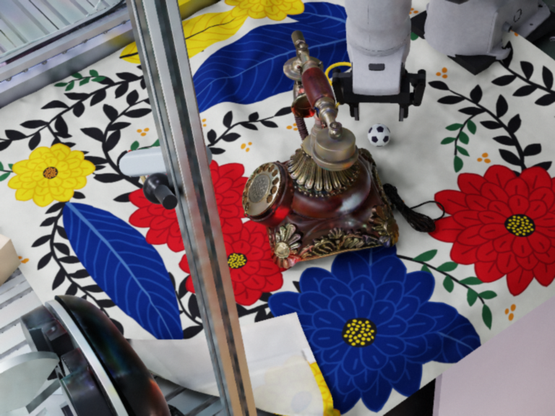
Prompt: Camera distance of pixel column 285, row 27? Use a full sentence.
Response: From where the picture was taken, pixel column 285, row 27 is about 5.9 ft away.

Prompt: what is distance of the rotary phone @ column 292, row 212 to the camera
Use a full sentence.
Response: The distance from the camera to the rotary phone @ column 292, row 212 comes out to 4.6 ft.

Prompt: how far the small soccer ball @ column 374, row 135 from the rotary phone @ column 292, row 212
Reply in plain English.
Response: Straight-line distance, the small soccer ball @ column 374, row 135 to the rotary phone @ column 292, row 212: 0.8 ft.

Prompt: Check whether pixel column 311, row 76 lies at a greater depth than the small soccer ball @ column 374, row 135. True or false?
Response: False.

Prompt: Estimate the camera's range to pixel column 152, row 164. Use a full sentence.
Response: The distance between the lens and pixel column 152, row 164 is 3.1 ft.

Prompt: depth from camera for the black bundled phone cable @ column 426, row 227
Use a full sentence.
Response: Relative to the camera, the black bundled phone cable @ column 426, row 227 sits at a depth of 4.8 ft.

Prompt: Find the depth of pixel column 15, row 133. Use a full sentence.
Response: The picture puts pixel column 15, row 133 at a depth of 5.5 ft.

Prompt: Could you check if pixel column 85, row 349 is closer to the camera than 8 ft? True or false?
Response: True.

